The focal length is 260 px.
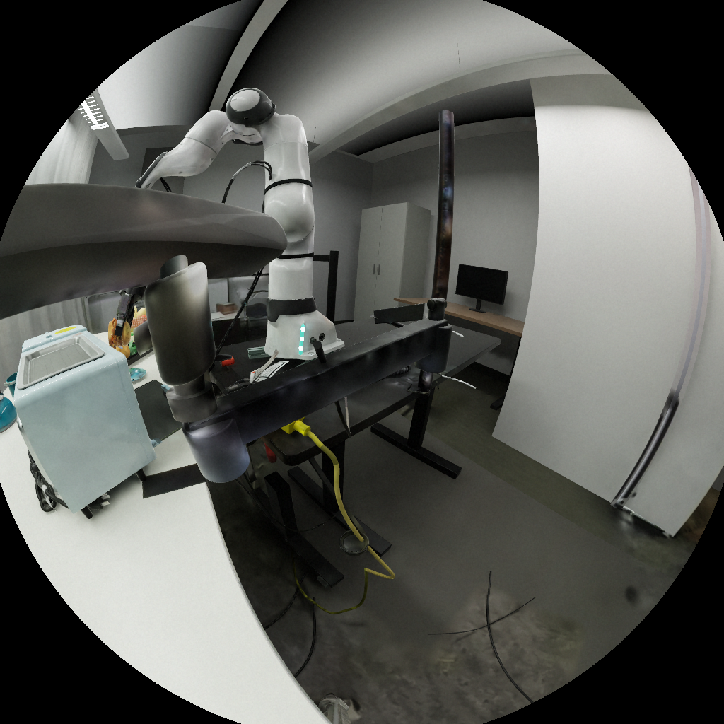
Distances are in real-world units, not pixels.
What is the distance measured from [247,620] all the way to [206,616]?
0.147 feet

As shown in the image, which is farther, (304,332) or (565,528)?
(565,528)

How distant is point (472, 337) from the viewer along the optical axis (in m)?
1.159

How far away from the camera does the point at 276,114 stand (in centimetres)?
40.4

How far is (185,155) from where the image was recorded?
385mm

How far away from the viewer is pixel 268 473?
129.0 centimetres

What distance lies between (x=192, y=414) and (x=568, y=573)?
150.7cm

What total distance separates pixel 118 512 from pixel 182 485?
0.396ft

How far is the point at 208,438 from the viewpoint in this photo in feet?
0.356

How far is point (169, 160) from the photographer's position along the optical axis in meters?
0.371

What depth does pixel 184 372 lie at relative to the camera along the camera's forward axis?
0.095 meters

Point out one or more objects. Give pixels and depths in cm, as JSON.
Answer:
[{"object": "light blue breakfast station", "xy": [80, 424], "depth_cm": 18.3}, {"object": "metal tray", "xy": [68, 348], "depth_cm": 26.0}]

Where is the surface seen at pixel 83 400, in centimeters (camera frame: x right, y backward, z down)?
(-34.0, -18.9, 4.7)

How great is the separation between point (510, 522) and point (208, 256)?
1.509 m

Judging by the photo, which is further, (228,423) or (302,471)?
(302,471)

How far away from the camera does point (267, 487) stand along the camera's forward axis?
0.824 m

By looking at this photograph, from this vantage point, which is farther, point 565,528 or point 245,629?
point 565,528

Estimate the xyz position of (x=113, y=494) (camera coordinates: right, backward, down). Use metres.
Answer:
(-0.385, -0.238, 0.205)
